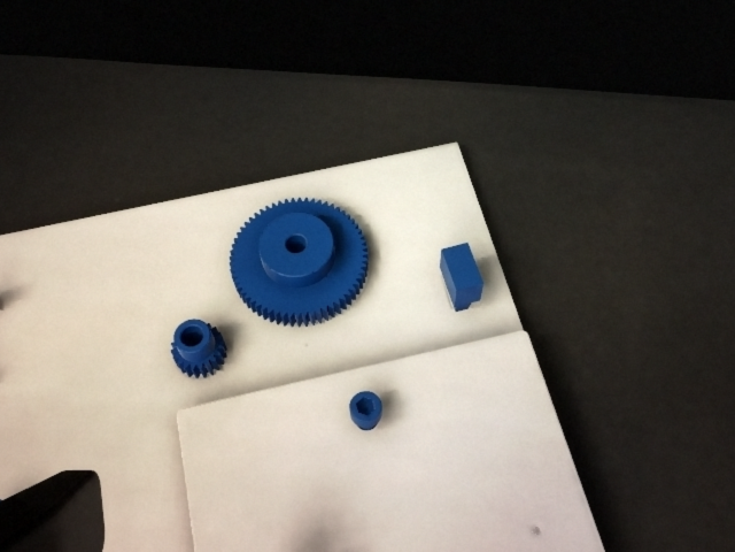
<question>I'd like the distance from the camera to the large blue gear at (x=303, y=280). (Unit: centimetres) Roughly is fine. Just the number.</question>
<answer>37</answer>
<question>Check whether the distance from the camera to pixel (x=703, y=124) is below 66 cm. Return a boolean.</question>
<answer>True</answer>
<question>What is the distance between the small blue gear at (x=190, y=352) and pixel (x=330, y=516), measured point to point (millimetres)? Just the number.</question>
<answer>89</answer>
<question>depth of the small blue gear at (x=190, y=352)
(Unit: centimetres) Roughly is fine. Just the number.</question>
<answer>36</answer>
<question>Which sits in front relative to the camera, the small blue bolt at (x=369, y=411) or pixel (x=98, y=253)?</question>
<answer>small blue bolt at (x=369, y=411)</answer>
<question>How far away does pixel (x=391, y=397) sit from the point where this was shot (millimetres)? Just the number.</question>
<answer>351</answer>
